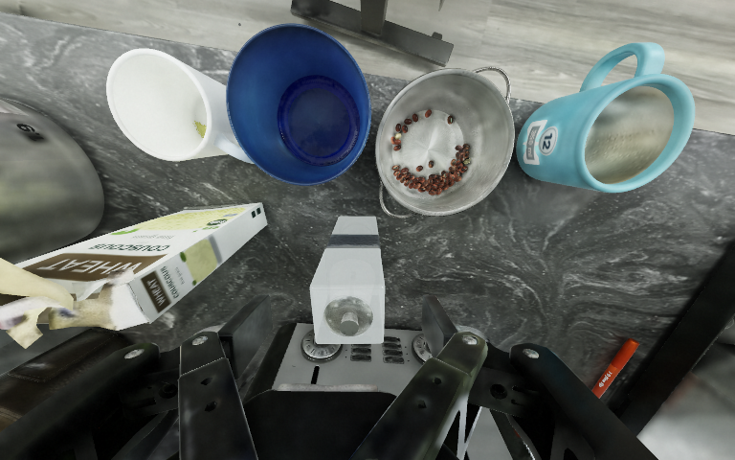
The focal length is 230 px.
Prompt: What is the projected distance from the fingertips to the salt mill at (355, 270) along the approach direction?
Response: roughly 1.3 centimetres

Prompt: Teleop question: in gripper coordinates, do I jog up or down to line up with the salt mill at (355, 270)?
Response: up

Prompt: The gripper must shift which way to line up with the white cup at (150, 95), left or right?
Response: left

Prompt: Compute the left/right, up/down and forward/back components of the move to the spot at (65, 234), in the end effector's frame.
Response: 31.4 centimetres left; 2.1 centimetres up; 10.6 centimetres forward

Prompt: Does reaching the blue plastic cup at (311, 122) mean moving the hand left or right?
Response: left

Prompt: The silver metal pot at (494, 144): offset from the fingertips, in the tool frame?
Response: 13.5 centimetres right; 11.2 centimetres up; 9.7 centimetres forward

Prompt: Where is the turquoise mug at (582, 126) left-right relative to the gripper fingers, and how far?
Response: 17.2 centimetres right

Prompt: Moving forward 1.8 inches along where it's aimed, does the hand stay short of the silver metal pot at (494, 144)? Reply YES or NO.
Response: YES

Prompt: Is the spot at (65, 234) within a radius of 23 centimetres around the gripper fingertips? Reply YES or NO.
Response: NO

